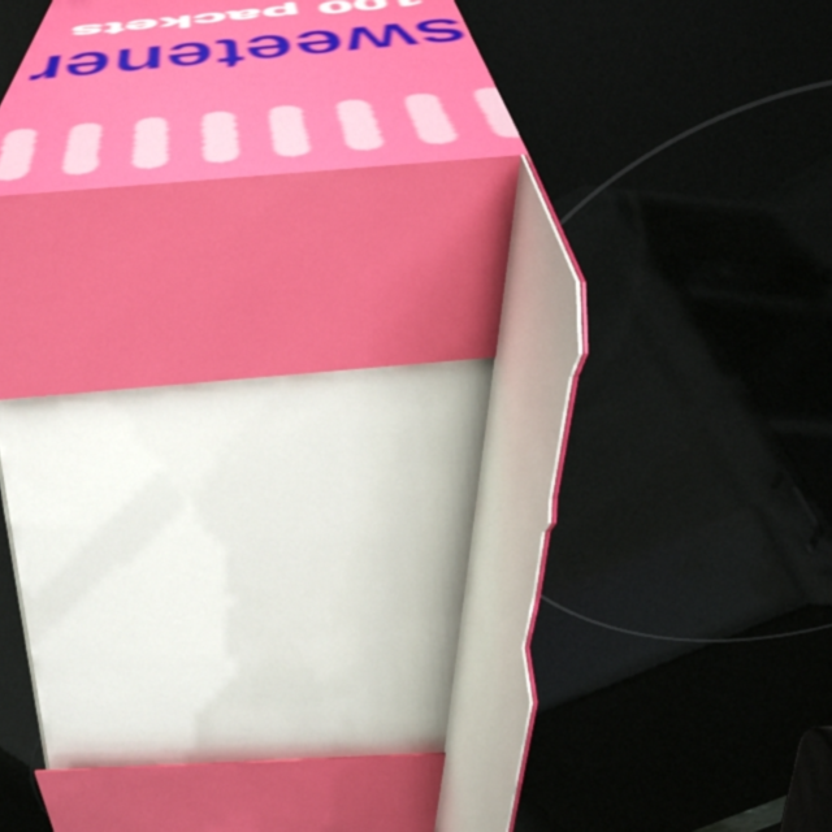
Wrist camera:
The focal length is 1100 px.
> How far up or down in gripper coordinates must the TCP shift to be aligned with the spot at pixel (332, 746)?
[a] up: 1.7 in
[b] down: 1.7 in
b
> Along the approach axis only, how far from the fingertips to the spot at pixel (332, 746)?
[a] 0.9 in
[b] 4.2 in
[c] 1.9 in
c
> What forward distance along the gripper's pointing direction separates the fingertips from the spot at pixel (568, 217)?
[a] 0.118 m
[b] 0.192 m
b
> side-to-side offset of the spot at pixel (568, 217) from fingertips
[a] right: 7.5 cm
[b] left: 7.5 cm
a
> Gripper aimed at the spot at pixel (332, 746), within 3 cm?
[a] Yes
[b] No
b
